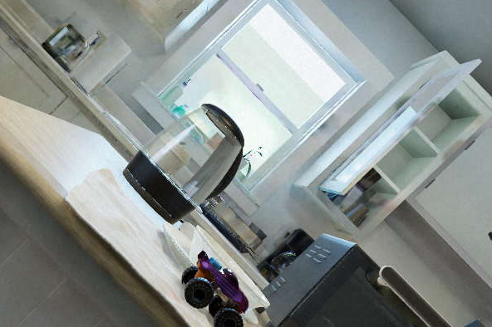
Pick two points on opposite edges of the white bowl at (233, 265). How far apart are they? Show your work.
Physical size ≈ 13.2 cm
Edges: (196, 228), (269, 305)
Size in pixels = √((269 − 196)² + (305 − 228)²) = 106 px
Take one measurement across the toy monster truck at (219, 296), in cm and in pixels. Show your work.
Physical size ≈ 7.6 cm
Edges: (190, 267), (243, 321)
Size in pixels = √((243 − 190)² + (321 − 267)²) = 76 px
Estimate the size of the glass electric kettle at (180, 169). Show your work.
Physical size ≈ 20.3 cm
Edges: (150, 195), (236, 123)
Size in pixels = √((236 − 150)² + (195 − 123)²) = 112 px
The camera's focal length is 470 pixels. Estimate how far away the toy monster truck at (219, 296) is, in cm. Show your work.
Distance = focal length × physical size / size in pixels = 470 × 7.6 / 76 = 47.0 cm
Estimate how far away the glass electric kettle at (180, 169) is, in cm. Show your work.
Distance = focal length × physical size / size in pixels = 470 × 20.3 / 112 = 85.2 cm
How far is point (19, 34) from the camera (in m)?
2.011
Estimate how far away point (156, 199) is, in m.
0.828
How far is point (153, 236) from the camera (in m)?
0.571
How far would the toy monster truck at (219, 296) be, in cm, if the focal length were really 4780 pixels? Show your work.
Distance = focal length × physical size / size in pixels = 4780 × 7.6 / 76 = 478.0 cm
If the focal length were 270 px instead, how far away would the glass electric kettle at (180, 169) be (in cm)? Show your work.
Distance = focal length × physical size / size in pixels = 270 × 20.3 / 112 = 48.9 cm
